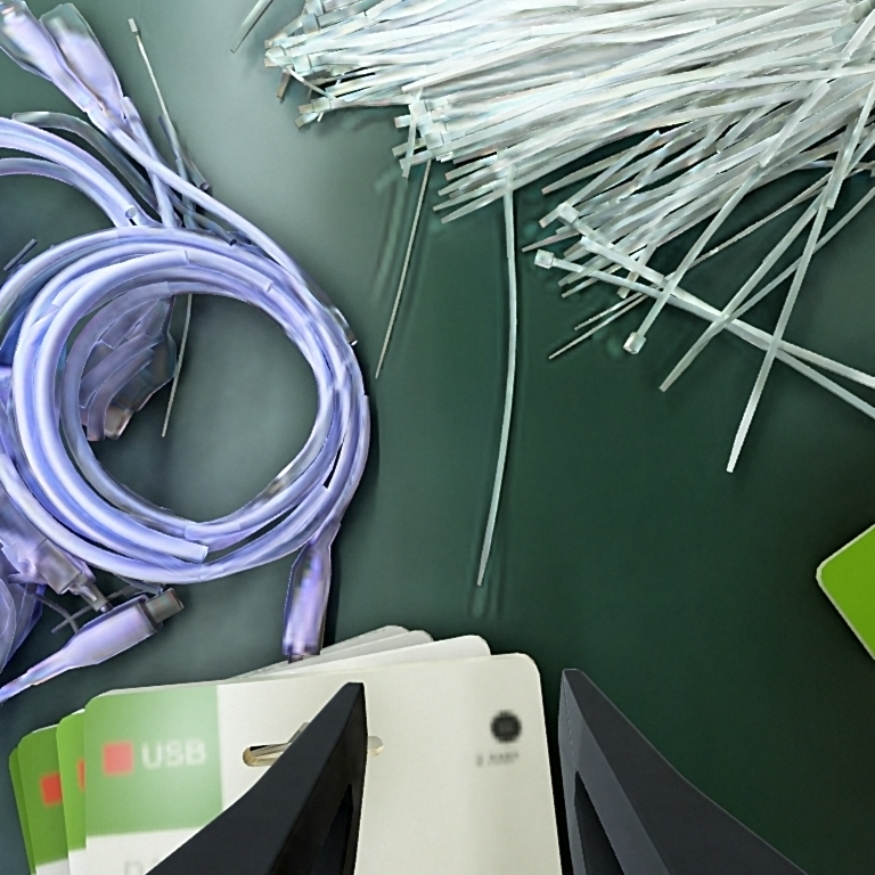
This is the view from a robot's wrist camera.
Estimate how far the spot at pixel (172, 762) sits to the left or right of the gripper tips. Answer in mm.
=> 64 mm to the left
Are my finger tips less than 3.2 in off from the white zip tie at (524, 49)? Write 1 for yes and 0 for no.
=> 0
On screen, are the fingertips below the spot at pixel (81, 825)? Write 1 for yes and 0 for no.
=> 0
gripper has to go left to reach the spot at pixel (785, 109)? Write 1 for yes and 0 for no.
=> 0
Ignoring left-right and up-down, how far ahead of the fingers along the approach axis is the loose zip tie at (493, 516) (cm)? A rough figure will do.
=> ~6 cm
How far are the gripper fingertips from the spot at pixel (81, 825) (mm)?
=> ~104 mm
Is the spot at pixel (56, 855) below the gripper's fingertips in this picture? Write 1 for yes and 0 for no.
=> 1
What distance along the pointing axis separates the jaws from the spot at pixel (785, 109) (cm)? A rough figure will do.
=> ~11 cm
